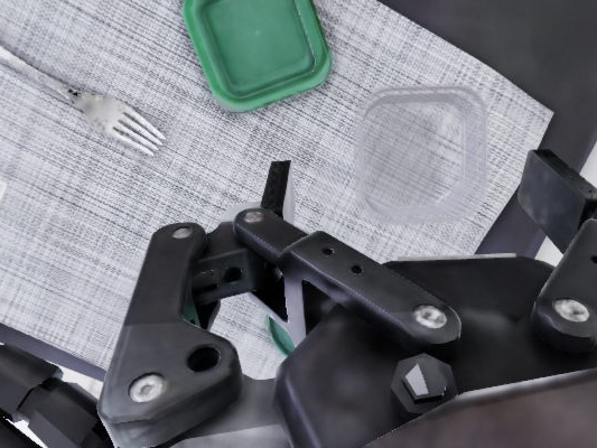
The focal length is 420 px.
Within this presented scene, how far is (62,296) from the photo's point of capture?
32.2cm

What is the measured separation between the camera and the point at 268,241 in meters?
0.106

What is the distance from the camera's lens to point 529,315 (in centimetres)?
8.2

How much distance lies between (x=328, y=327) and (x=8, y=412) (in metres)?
0.062

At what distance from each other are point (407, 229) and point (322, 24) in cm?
16.1

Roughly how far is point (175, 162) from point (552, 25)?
0.294 meters

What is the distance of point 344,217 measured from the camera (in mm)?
319

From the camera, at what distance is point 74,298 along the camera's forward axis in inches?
12.68

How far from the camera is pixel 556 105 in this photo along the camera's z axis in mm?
311

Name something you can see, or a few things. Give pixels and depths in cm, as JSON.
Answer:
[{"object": "silver fork", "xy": [112, 112], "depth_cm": 30.3}, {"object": "clear plastic container", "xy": [406, 166], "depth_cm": 31.1}]

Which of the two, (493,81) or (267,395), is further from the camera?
(493,81)

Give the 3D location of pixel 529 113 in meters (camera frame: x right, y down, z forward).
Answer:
(0.172, -0.082, 0.308)

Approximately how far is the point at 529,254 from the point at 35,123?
0.378 metres

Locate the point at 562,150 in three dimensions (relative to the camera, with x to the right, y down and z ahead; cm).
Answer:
(20.3, -5.6, 31.6)

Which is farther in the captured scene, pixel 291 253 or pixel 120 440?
pixel 291 253

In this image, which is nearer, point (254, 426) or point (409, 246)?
point (254, 426)

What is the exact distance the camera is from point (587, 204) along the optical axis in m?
0.118

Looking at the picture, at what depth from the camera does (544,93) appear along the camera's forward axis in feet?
1.017
